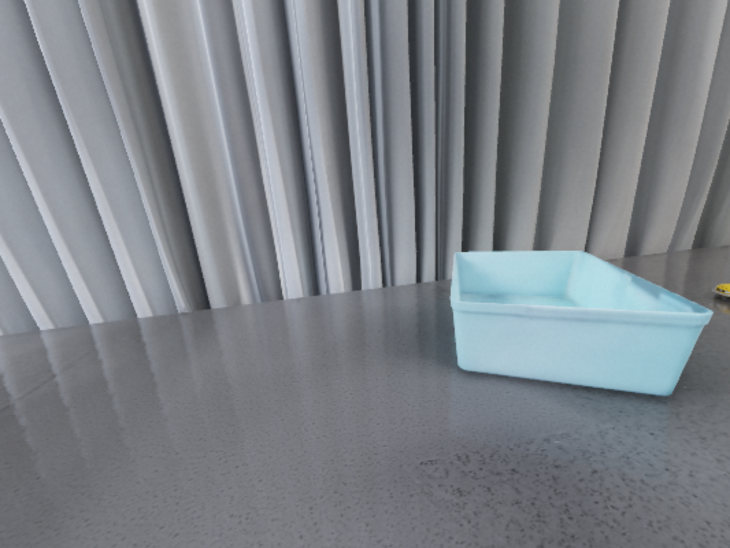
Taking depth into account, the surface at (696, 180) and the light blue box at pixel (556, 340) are 99.8 centimetres apart.
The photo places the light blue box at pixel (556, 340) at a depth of 31.1 centimetres.
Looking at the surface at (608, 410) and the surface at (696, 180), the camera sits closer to the surface at (608, 410).
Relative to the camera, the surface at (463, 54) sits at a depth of 60.3 centimetres.
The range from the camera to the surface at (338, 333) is 49.3 centimetres.
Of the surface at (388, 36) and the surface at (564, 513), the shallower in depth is the surface at (564, 513).
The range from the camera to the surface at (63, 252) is 57.0 centimetres.
